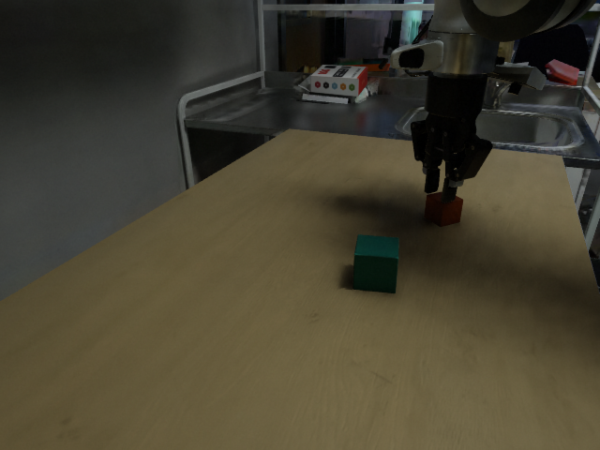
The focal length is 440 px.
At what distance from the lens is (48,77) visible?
0.921 m

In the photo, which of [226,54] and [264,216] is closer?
[264,216]

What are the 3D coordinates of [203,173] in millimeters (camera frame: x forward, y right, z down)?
(1528, -331, -176)

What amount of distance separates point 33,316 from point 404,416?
0.412m

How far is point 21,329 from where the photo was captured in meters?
0.479

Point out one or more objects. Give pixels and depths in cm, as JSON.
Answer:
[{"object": "flat white box", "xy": [341, 97], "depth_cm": 148.1}, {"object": "green block", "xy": [381, 256], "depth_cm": 50.5}, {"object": "red block", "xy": [441, 216], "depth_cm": 66.4}]

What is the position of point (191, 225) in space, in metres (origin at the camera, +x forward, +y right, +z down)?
(0.693, -0.169, 0.001)

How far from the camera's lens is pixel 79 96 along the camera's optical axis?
1.000m

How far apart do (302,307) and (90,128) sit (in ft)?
2.623

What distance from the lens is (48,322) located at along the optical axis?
49.0cm

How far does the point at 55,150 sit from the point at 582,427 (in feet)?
3.364

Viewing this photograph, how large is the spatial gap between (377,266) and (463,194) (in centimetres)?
35.1

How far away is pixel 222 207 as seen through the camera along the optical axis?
75.0 cm

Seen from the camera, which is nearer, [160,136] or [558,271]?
[558,271]

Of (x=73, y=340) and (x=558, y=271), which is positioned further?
(x=558, y=271)

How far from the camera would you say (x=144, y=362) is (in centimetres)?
43.3

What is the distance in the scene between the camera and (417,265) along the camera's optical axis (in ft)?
1.900

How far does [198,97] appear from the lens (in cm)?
142.8
